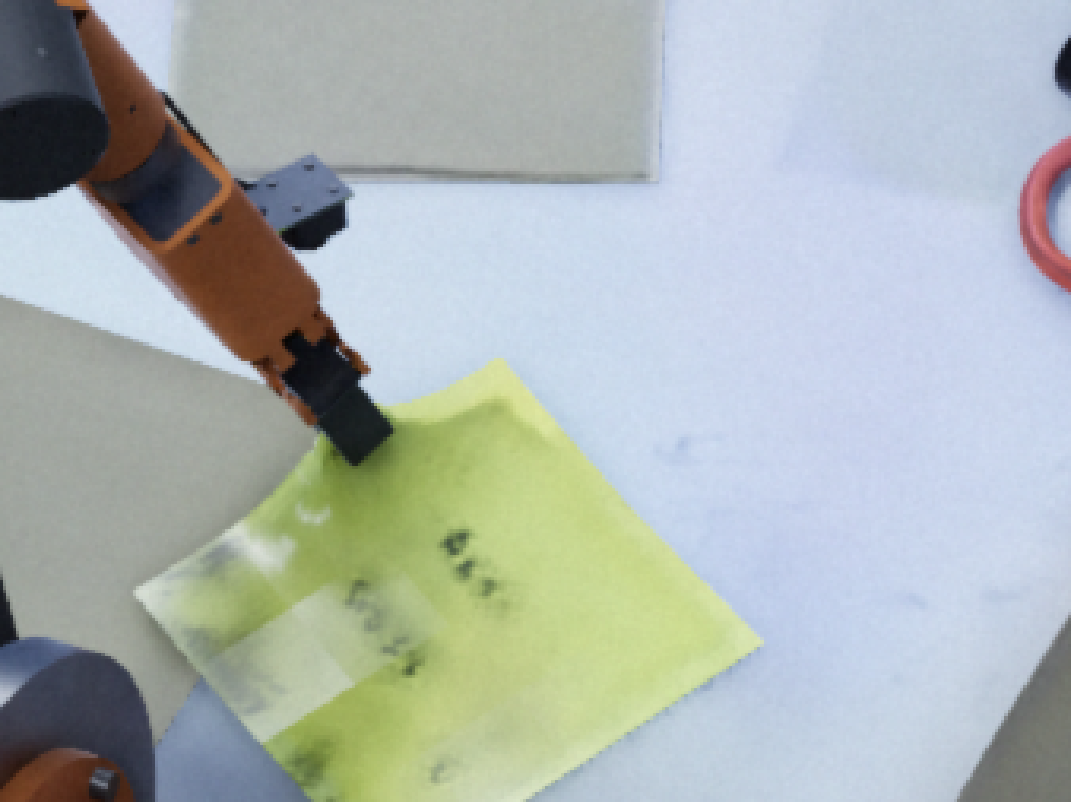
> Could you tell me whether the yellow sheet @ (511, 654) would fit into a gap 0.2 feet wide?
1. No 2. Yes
1. No
